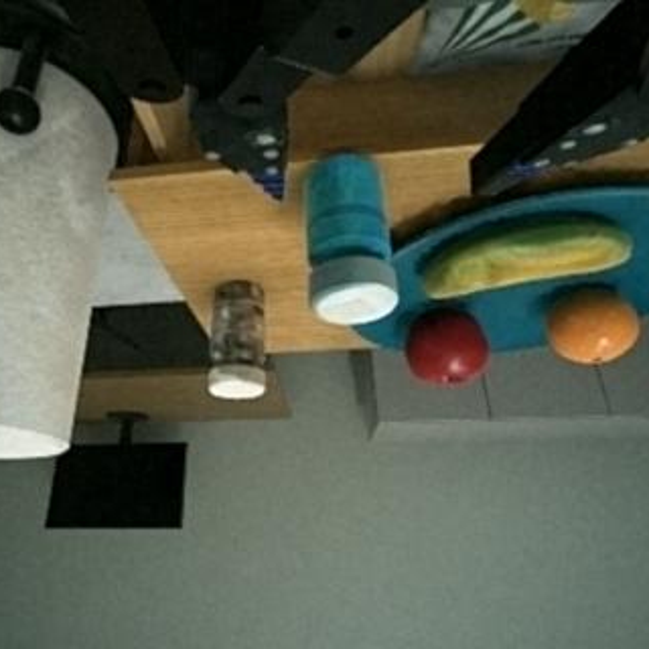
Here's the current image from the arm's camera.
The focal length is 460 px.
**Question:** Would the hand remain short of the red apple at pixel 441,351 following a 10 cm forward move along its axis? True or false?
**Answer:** true

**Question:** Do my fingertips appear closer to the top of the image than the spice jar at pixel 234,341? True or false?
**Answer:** true

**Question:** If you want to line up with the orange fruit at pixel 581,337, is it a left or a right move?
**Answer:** right

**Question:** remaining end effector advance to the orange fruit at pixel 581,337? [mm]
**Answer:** 191 mm

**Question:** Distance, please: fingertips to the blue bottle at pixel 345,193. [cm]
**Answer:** 5.9 cm

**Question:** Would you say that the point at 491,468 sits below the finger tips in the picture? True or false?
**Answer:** true

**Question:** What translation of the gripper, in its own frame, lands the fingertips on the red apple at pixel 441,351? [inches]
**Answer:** 3.8 in to the right, 2.6 in down, 8.3 in forward

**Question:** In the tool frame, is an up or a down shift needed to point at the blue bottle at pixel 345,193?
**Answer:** up

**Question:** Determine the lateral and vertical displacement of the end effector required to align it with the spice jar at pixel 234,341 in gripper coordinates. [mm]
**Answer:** 70 mm to the left, 57 mm down

